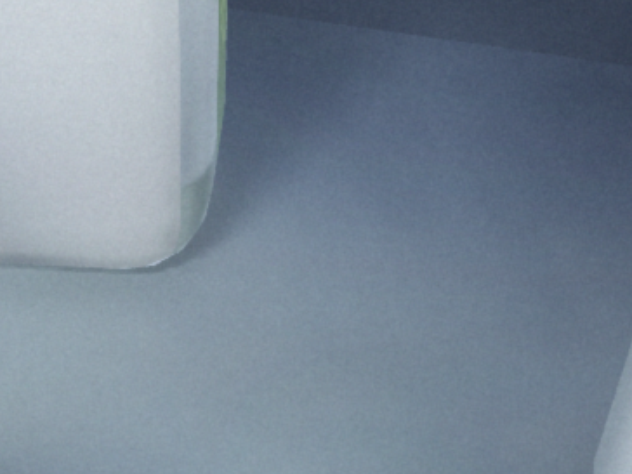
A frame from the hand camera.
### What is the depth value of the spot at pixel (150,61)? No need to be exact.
19 cm

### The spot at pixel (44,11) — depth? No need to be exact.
18 cm

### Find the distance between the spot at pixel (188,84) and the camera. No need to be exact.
20 cm

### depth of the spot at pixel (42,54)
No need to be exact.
19 cm

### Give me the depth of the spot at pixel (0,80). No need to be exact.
19 cm

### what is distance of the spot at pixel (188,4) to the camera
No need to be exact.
19 cm

